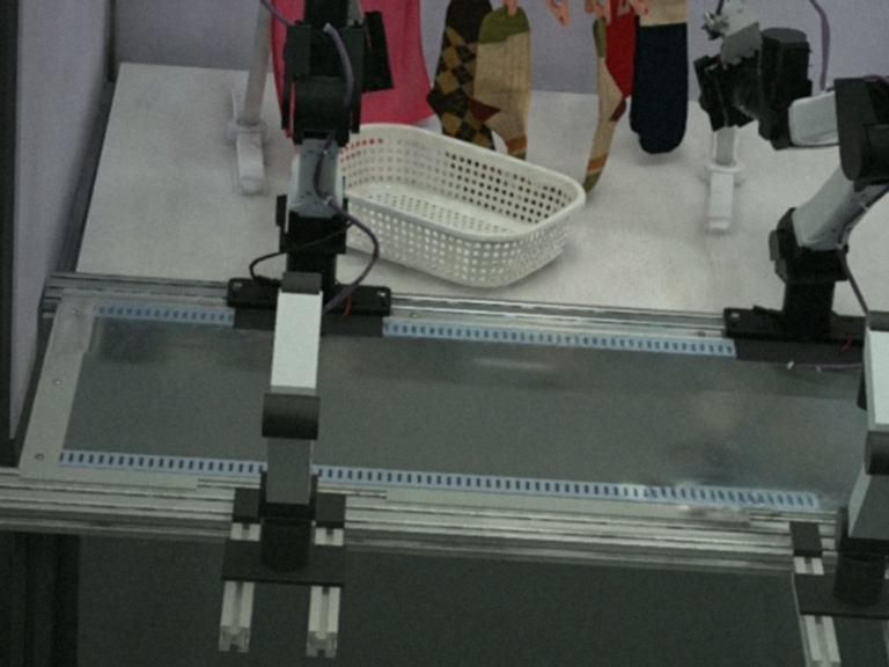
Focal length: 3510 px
A string stretched from the beige ribbed sock at pixel x=496, y=73 to the white perforated basket at pixel x=453, y=253 would measure 0.3 m.
Measured in 3D, the distance from the dark navy sock at pixel x=655, y=29 to the clothes rack at pixel x=250, y=163 is 0.6 m.
